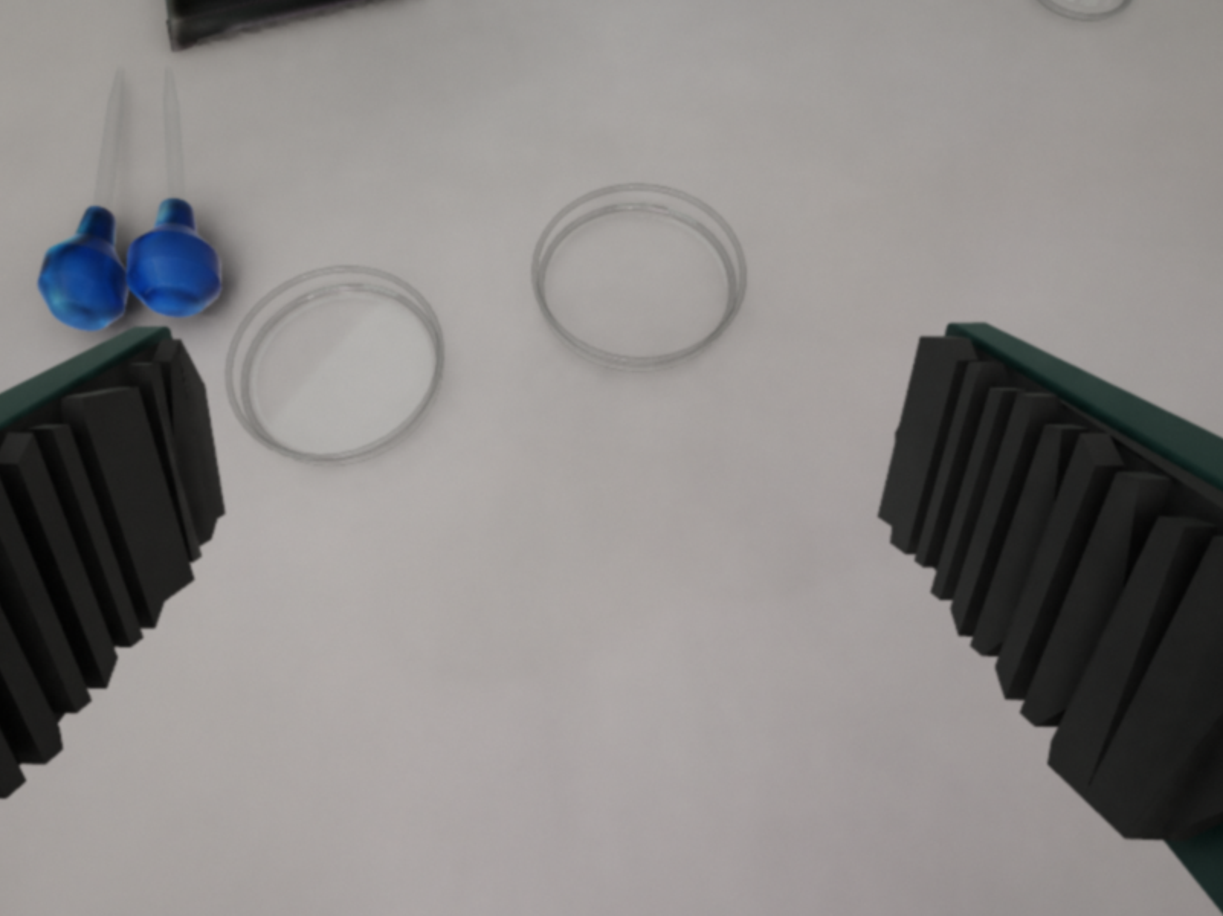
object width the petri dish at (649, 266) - 9 centimeters
